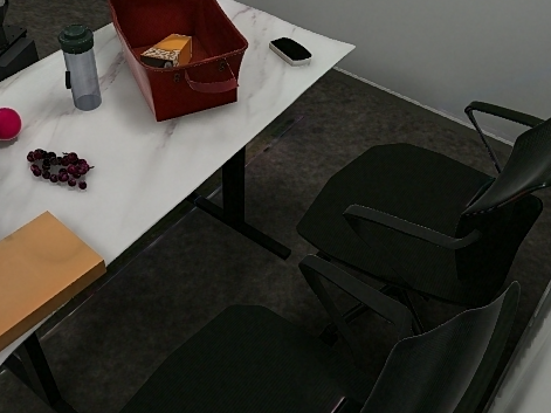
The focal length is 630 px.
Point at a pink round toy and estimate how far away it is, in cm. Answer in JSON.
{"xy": [8, 125], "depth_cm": 140.9}
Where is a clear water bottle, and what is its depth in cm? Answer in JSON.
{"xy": [83, 100], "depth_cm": 150.8}
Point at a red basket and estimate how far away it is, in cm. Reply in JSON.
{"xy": [225, 52], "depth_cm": 157.2}
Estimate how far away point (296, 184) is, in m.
2.38
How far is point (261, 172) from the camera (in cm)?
242.1
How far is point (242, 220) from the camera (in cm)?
218.8
